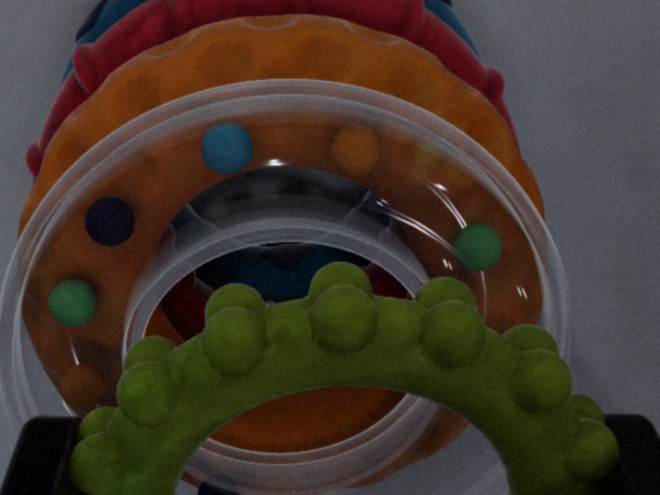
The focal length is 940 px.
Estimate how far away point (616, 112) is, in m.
0.218
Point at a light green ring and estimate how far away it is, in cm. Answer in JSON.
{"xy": [530, 442], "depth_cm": 10.6}
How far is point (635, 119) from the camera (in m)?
0.219
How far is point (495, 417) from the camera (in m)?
0.104
